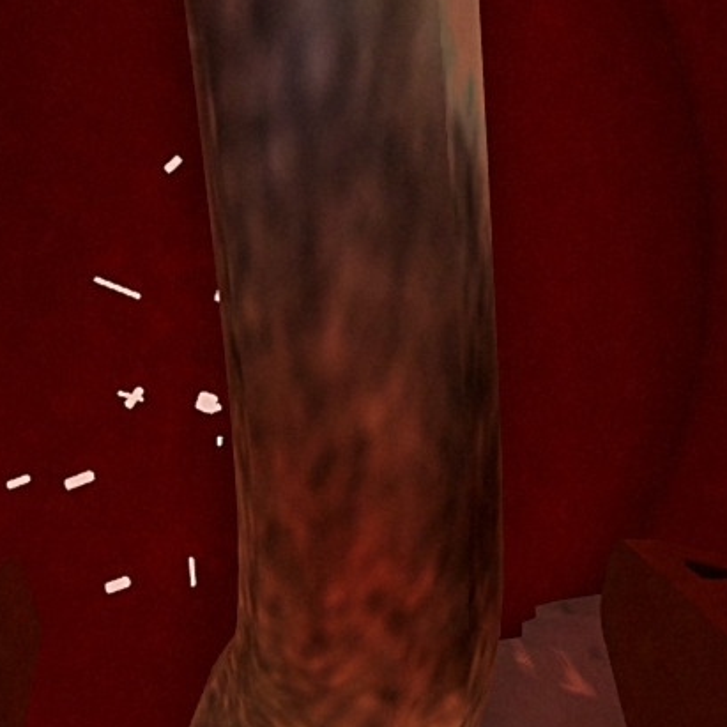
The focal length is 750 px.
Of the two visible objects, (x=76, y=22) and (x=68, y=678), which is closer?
(x=76, y=22)

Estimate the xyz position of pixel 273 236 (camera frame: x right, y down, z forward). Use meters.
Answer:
(-0.010, -0.014, 0.084)

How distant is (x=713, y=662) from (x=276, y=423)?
0.170ft

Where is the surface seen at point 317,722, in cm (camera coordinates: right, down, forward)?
(-0.6, 4.9, 10.0)

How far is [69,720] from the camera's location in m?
0.139

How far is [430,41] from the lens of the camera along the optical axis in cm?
8.0

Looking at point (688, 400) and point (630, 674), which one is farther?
point (688, 400)

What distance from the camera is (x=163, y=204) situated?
112 millimetres

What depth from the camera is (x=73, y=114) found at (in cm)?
10.5

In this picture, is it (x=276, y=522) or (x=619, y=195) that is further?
(x=619, y=195)

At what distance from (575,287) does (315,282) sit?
6.2 cm

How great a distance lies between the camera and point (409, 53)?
79 mm

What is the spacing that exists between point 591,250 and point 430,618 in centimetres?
6.8

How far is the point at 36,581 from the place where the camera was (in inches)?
5.04

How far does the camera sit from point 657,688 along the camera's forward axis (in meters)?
0.081

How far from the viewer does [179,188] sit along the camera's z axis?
112 mm

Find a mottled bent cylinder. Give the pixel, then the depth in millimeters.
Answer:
(298,85), 78 millimeters

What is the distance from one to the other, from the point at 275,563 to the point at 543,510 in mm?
66
